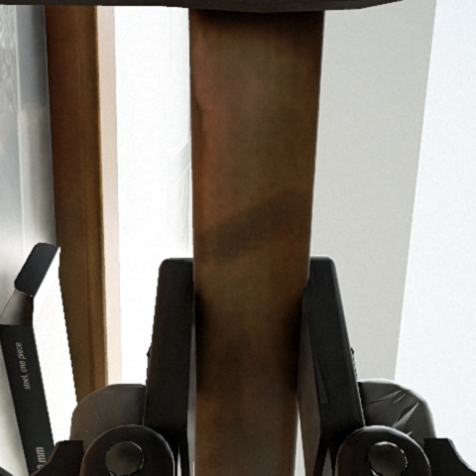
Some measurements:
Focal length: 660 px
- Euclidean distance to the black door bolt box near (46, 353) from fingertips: 0.26 m
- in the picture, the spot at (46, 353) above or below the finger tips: below
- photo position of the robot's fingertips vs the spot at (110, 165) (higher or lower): lower
